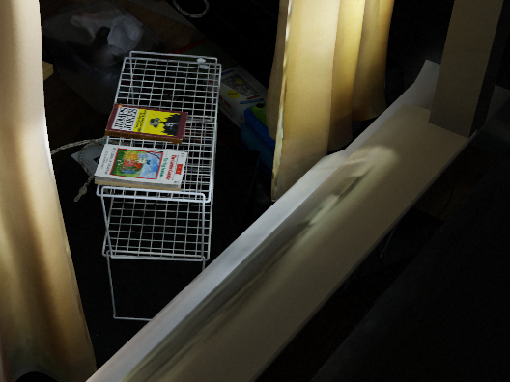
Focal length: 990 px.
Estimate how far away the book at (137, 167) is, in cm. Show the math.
Real size ≈ 19.2 cm
Opposite edges: (98, 163), (183, 172)
Apparent size = √((183 − 98)² + (172 − 163)²) = 85 px
Depth = focal length × real size / apparent size = 990 × 19.2 / 85 = 223.6 cm
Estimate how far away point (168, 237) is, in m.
2.631
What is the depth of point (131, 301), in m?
2.464
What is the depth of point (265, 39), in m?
3.131
